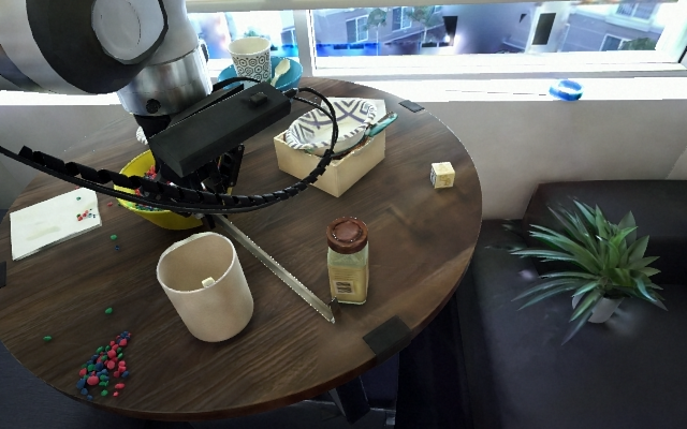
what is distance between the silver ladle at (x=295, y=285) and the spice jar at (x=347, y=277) 74 millimetres.
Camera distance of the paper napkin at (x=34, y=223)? 597 millimetres.
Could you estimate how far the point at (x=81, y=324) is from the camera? 468 millimetres.
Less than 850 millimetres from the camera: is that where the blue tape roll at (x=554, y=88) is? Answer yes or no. No.
